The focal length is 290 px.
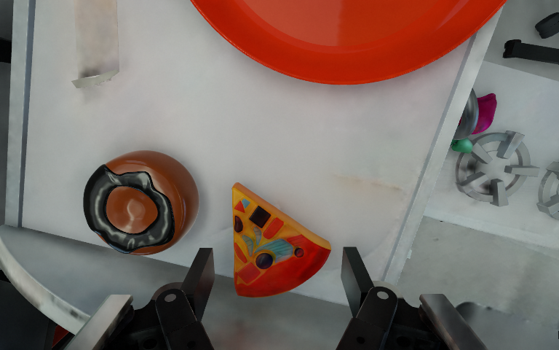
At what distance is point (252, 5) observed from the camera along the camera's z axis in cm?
15.4

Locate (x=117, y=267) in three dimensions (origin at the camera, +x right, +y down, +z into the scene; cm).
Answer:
(-10.4, 5.9, 18.5)

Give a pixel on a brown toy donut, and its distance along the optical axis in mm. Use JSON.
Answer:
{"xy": [150, 192], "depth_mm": 152}

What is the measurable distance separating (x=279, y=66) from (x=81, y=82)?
0.378 feet

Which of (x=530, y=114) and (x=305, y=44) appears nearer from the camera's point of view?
(x=305, y=44)

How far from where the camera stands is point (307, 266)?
17.2 centimetres

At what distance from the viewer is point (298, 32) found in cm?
15.6

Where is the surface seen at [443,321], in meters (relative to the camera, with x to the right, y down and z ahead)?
(0.059, 0.052, 0.103)

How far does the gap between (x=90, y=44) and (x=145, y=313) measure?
0.480 feet

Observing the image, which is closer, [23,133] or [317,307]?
[23,133]

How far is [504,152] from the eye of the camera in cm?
52.2

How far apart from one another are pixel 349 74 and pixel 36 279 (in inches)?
7.82

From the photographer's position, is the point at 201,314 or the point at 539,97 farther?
the point at 539,97

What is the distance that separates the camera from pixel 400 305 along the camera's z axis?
0.400 ft

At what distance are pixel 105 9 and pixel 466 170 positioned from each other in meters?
0.594

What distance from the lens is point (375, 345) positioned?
0.090 metres

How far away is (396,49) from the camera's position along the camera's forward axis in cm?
15.6

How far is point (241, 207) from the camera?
16.6 centimetres
